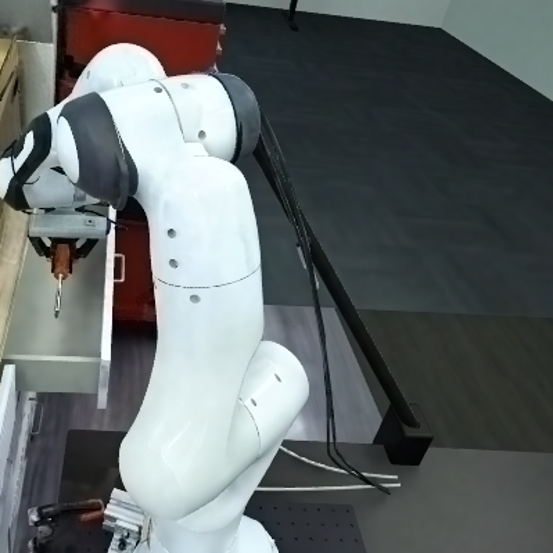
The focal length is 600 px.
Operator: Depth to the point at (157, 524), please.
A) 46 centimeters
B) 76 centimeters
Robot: B
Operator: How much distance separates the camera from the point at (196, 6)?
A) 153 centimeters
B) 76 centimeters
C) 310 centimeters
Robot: A
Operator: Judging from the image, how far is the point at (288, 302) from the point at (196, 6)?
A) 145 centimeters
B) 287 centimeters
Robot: A
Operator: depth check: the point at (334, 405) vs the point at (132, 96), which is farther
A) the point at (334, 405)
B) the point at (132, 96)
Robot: A
